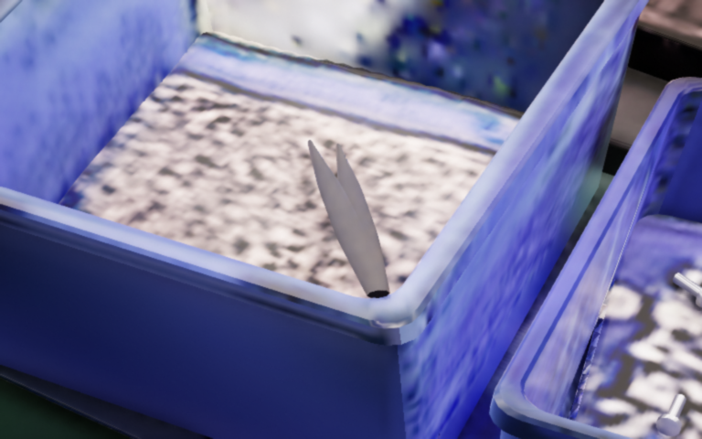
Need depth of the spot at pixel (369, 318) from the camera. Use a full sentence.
The distance between the lens and the spot at pixel (369, 318) is 515mm.

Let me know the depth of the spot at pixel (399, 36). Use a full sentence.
The spot at pixel (399, 36) sits 651mm from the camera.

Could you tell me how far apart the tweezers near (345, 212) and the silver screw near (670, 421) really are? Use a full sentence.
The distance separating the tweezers near (345, 212) and the silver screw near (670, 421) is roughly 82mm.

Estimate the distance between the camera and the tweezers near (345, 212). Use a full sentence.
The tweezers near (345, 212) have a depth from the camera of 572mm.

